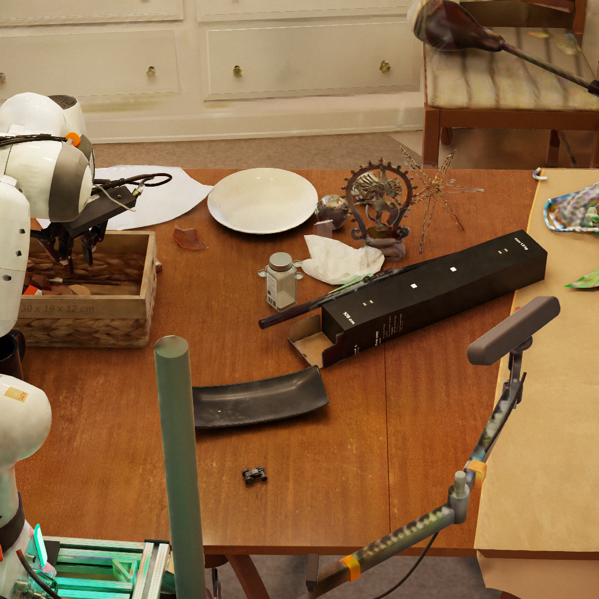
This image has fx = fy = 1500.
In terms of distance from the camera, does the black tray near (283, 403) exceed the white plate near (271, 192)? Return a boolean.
False
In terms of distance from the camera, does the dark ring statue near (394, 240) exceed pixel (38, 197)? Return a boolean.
True
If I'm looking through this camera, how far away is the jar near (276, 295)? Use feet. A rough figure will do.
About 9 feet
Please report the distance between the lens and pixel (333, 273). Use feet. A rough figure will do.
About 9 feet
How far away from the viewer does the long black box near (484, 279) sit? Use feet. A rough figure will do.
About 9 feet
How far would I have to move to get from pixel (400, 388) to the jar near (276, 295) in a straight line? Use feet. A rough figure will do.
About 1 foot
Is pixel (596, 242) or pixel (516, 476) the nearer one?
Pixel (516, 476)
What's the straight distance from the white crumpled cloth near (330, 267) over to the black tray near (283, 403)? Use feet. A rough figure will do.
About 1 foot
